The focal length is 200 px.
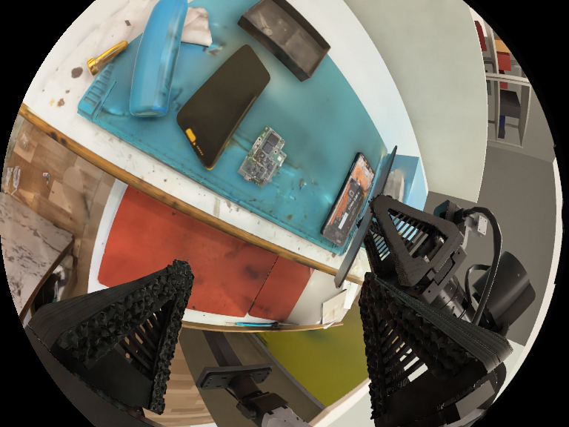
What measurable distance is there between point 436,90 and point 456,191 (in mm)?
485

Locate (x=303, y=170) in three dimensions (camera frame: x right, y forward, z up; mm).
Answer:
(26, 265, 60)

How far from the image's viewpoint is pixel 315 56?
8.78 inches

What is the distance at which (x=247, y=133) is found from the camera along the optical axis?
0.20 m

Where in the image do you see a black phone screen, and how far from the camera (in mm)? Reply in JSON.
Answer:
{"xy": [241, 83], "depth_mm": 178}

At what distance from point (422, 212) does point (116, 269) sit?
34.5 cm

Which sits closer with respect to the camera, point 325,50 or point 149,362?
point 149,362

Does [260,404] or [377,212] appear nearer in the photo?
[377,212]

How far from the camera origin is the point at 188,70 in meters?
0.14

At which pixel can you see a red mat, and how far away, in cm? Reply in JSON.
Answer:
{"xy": [270, 305], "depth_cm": 36.1}

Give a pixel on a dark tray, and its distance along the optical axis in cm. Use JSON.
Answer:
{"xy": [270, 26], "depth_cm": 17.2}

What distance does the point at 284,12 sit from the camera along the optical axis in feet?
0.56

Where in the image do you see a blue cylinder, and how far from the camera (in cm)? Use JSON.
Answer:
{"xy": [163, 64], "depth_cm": 10.5}

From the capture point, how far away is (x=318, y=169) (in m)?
0.28

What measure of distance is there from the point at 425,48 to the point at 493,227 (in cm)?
40.0

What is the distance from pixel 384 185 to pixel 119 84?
271 millimetres

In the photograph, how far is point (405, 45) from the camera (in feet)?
0.83

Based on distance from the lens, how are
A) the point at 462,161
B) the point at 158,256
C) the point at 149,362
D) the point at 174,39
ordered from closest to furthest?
the point at 149,362, the point at 174,39, the point at 158,256, the point at 462,161

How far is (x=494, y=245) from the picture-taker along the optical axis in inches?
3.38

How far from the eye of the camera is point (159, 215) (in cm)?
20.7

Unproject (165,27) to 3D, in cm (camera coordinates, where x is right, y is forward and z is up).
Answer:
(-10.1, 9.0, 15.8)

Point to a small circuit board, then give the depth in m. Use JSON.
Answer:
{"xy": [254, 163], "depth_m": 0.217}
